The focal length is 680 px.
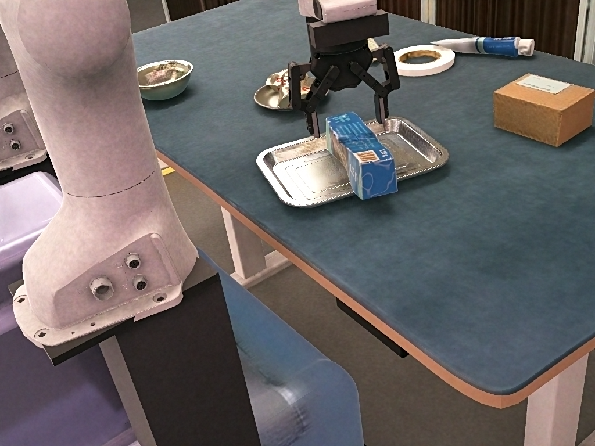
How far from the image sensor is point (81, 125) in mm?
666

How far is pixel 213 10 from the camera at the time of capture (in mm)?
1758

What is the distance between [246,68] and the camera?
1.38 meters

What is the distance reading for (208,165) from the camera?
1.05m

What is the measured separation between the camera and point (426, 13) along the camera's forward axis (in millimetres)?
1640

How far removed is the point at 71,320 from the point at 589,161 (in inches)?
27.26

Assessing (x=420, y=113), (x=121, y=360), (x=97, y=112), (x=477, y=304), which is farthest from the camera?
(x=420, y=113)

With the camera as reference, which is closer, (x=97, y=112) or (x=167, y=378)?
(x=97, y=112)

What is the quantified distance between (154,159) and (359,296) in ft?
0.89

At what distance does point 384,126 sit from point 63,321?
56.5 centimetres

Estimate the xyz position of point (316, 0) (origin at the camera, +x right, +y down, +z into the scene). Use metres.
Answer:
(0.023, -0.258, 0.788)

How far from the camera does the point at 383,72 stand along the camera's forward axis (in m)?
1.27

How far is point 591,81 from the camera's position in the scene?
3.685 feet

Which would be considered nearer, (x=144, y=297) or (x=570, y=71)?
(x=144, y=297)

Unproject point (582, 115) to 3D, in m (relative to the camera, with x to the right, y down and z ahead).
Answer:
(0.406, -0.154, 0.969)

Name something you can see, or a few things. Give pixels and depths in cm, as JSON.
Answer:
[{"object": "white tape roll", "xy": [437, 65], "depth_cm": 122.7}, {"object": "silver metal bowl", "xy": [163, 85], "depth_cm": 125.1}, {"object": "blue biscuit box", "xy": [371, 174], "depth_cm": 85.0}, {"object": "brown cardboard box", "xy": [544, 110], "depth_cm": 94.9}]

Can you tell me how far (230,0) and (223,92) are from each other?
0.93 metres

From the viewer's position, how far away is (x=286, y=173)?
99.6cm
